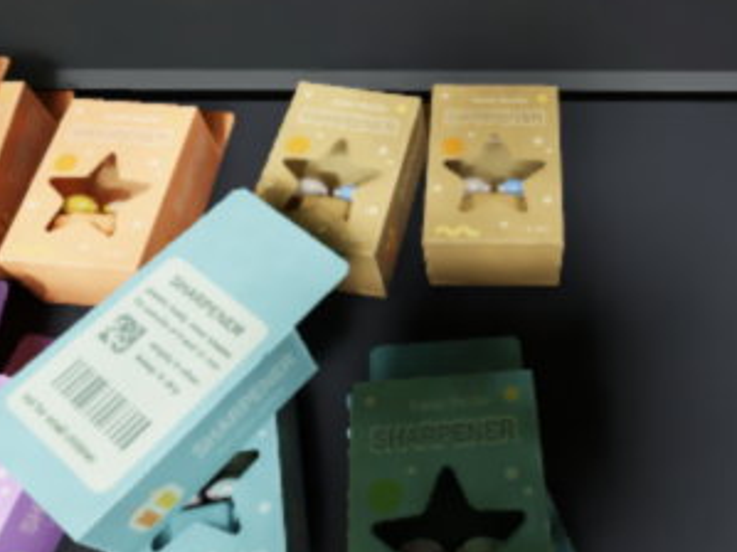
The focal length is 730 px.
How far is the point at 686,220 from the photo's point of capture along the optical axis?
28.6 cm

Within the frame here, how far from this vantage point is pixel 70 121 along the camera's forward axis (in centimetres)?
31.7

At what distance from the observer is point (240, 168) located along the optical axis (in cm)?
33.5

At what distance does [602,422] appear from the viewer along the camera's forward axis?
250 millimetres

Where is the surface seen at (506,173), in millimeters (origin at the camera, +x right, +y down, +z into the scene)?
(61, -44, 311)

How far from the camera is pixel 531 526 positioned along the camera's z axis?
17.8cm

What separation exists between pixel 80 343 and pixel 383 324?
0.104 meters

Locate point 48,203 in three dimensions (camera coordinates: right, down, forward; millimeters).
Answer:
(-113, -26, 297)

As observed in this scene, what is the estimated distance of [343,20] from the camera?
1.088 ft

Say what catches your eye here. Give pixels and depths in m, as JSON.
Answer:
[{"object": "tilted blue small box", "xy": [178, 348], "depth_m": 0.221}, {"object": "brown small box", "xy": [472, 134], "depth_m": 0.285}]

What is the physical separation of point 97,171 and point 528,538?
0.818ft

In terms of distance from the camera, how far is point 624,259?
0.282 metres

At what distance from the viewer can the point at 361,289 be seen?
0.292 m
